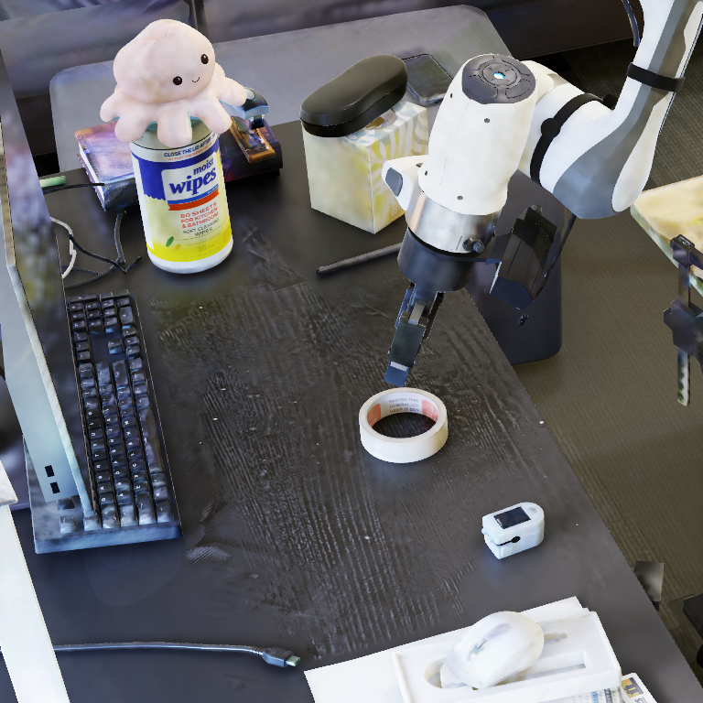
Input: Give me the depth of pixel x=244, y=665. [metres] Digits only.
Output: 2.00
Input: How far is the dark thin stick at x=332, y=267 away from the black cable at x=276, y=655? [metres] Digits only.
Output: 0.67
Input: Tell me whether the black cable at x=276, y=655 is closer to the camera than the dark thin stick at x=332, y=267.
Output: Yes
